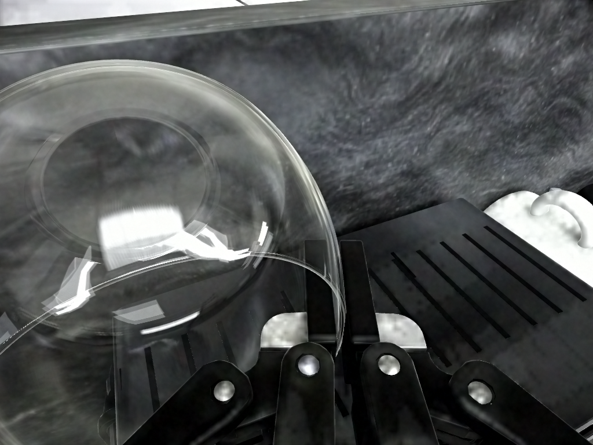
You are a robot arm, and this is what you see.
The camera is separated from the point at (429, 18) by 0.20m.
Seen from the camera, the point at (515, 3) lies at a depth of 0.22m.
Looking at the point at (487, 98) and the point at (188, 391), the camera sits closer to the point at (188, 391).
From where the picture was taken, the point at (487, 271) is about 0.22m away.
